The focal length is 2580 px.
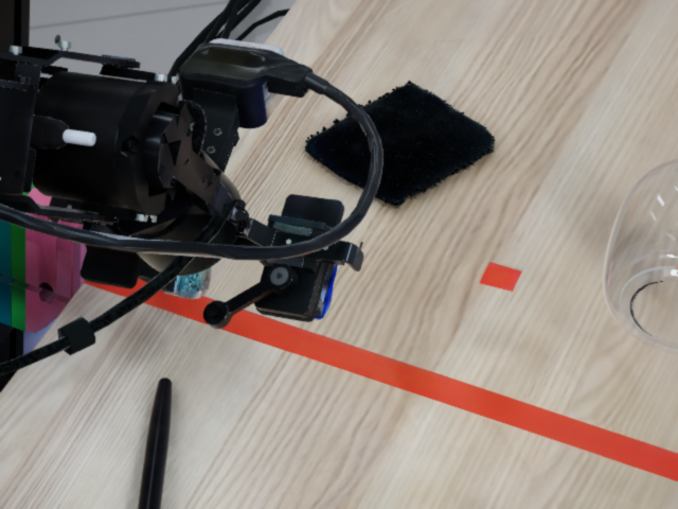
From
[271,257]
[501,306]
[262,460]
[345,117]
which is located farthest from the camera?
[345,117]

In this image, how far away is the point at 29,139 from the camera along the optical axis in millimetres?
1108

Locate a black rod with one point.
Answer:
[154,470]

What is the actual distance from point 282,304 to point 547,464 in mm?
198

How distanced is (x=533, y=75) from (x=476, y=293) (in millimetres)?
214

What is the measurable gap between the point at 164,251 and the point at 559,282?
0.440 m

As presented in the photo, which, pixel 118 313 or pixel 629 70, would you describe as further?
pixel 629 70

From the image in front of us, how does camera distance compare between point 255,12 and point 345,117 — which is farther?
point 255,12

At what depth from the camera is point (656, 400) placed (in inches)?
54.99

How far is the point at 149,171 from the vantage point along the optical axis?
3.726ft

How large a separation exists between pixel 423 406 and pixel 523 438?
5.7 centimetres

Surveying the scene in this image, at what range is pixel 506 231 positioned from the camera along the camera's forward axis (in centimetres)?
149.6

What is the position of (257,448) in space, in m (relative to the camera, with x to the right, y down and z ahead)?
(-0.042, 0.101, 1.346)

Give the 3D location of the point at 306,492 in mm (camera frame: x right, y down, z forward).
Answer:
(-17, 122, 1324)

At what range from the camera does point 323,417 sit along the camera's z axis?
1367 millimetres

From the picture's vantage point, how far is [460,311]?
144.0 centimetres

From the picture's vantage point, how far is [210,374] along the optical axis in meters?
1.385

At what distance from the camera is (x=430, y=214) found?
4.928ft
